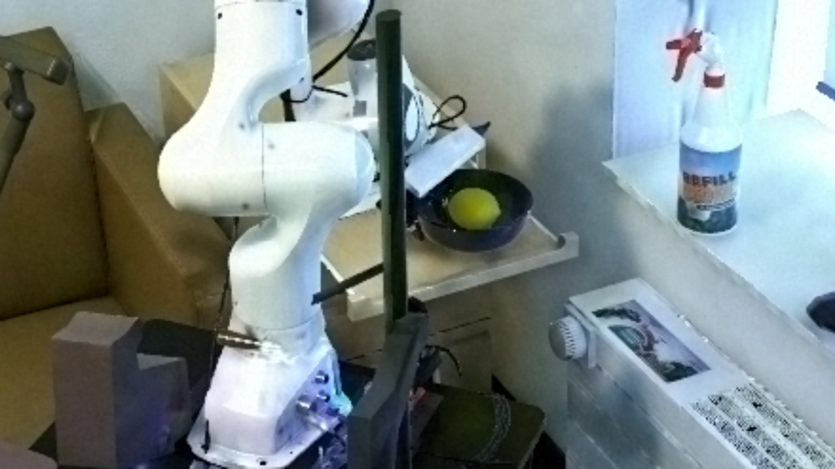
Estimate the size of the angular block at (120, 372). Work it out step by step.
Real span ≈ 19.1 cm
Edge pixels: (117, 315), (126, 468)
Apparent span = √((126 - 117)² + (468 - 315)²) = 153 px
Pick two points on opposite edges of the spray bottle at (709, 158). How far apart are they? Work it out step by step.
Real span ≈ 8.6 cm
Edge pixels: (679, 157), (741, 160)
Apparent span = √((741 - 679)² + (160 - 157)²) = 62 px
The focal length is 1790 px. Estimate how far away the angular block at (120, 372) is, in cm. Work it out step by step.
Distance = focal length · real span / apparent span = 1790 · 19.1 / 153 = 223.5 cm
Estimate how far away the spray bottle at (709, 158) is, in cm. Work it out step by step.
Distance = focal length · real span / apparent span = 1790 · 8.6 / 62 = 248.3 cm
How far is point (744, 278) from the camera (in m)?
2.50
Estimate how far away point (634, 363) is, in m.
2.62
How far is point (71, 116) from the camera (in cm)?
314.6
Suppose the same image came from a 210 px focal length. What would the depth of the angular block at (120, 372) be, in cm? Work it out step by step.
Distance = focal length · real span / apparent span = 210 · 19.1 / 153 = 26.2 cm
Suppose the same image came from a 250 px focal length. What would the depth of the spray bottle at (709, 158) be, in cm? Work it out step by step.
Distance = focal length · real span / apparent span = 250 · 8.6 / 62 = 34.7 cm
